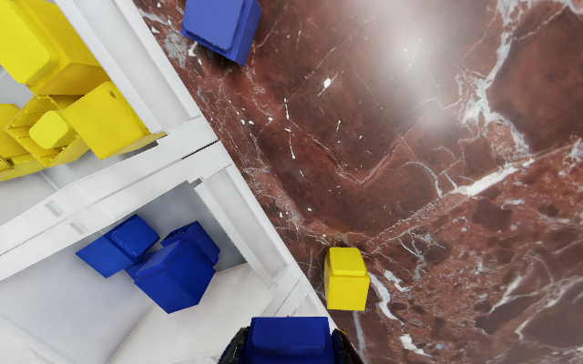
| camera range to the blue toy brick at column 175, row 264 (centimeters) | 14.4 |
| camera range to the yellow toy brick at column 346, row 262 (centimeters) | 16.1 |
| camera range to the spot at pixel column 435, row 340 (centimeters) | 22.6 |
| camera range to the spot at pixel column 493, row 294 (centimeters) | 19.1 |
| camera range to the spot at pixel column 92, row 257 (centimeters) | 15.9 |
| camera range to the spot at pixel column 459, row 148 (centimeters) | 13.9 |
